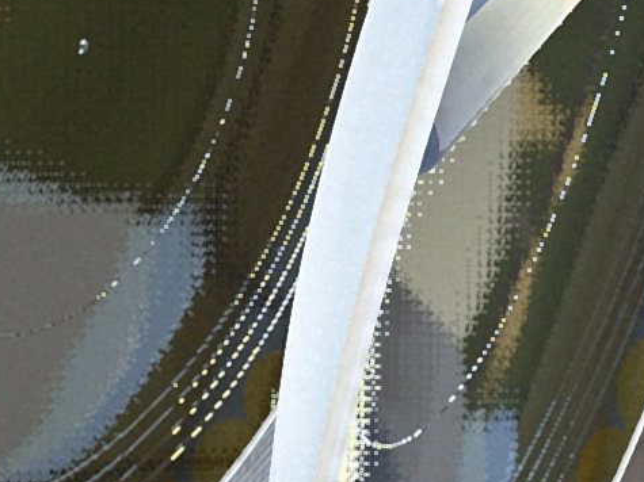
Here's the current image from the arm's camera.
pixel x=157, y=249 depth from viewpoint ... 10.7 in.
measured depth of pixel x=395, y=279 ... 6.8 in.
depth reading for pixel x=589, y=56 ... 8.9 in.
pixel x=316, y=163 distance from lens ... 12.0 in.
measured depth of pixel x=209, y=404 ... 11.4 in.
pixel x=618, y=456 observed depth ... 10.5 in.
